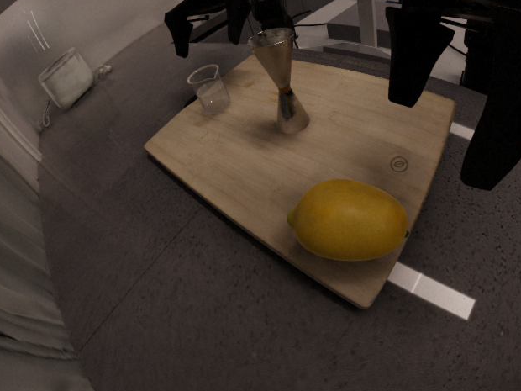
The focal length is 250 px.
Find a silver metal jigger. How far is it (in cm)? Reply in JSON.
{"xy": [271, 46], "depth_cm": 20.4}
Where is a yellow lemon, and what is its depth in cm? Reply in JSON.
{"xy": [327, 215], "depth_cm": 14.7}
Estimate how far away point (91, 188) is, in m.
0.37
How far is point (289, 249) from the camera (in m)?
0.20
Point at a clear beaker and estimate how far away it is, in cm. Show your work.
Pixel: (212, 103)
Endpoints: (196, 96), (223, 83)
Size in pixels = sqrt((223 - 196)**2 + (96 - 83)**2) = 30 px
Real size ~ 4.2 cm
Distance from the camera = focal length * real size / size in pixels = 250 * 4.2 / 30 = 35.0 cm
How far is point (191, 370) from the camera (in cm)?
16.7
